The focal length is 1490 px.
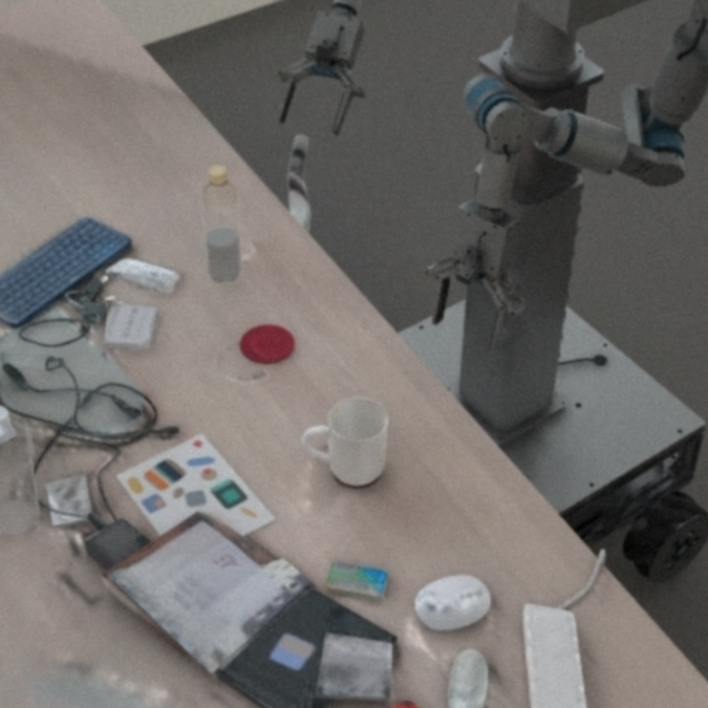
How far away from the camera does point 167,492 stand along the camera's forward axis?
2.194 m

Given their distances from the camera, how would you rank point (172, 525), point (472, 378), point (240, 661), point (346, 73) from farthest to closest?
point (472, 378)
point (346, 73)
point (172, 525)
point (240, 661)

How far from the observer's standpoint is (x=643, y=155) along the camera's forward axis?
6.981ft

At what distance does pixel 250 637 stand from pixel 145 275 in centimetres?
75.5

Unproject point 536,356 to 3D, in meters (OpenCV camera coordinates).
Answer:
(0.339, 0.004, 2.754)

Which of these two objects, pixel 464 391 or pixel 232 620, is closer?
pixel 232 620

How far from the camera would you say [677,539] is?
289.2 cm

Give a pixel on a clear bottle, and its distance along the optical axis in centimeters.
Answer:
(223, 198), 239.2 centimeters

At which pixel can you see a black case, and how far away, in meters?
(295,639), 2.001 meters

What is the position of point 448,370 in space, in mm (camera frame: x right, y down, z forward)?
(189, 33, 2980)

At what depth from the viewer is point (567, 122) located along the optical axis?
6.726 ft

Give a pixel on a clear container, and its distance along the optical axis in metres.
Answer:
[2,462], 2.023 metres

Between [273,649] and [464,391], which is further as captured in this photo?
[464,391]

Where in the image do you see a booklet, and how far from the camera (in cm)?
[213,612], 201.5 cm

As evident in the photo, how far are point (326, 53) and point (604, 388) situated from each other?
88.8 centimetres

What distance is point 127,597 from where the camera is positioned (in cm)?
200.7

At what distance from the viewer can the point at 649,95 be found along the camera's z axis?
219.5 centimetres

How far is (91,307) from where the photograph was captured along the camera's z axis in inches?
96.78

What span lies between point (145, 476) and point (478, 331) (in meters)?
0.790

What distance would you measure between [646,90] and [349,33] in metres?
0.621

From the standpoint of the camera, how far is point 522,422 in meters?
2.862

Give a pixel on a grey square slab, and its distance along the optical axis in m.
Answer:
[356,660], 1.969 m
